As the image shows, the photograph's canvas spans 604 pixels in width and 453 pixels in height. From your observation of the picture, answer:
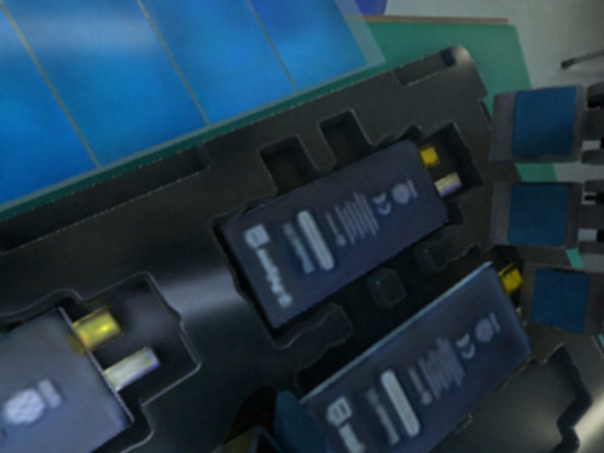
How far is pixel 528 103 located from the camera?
12.8 cm

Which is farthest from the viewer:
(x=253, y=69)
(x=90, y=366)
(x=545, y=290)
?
(x=253, y=69)

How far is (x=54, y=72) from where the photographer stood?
5.75 inches

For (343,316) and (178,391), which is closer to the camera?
(178,391)

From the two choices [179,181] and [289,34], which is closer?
[179,181]

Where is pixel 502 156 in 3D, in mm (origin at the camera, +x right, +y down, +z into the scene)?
(74, -25, 135)

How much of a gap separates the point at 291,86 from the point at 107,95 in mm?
74

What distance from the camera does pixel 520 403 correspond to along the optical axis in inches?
6.76

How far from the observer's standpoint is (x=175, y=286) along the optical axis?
0.418 ft

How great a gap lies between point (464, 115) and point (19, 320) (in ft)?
0.64

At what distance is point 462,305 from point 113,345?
0.412 ft

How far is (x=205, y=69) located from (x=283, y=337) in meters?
0.11

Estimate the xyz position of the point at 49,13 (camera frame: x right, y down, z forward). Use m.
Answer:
(-0.091, -0.077, 0.149)

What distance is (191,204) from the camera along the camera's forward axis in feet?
0.44

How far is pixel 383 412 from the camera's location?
0.12m

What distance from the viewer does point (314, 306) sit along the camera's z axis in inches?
5.85

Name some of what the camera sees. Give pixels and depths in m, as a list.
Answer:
- battery (410,389): 0.129 m

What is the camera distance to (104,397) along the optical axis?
11.8 cm
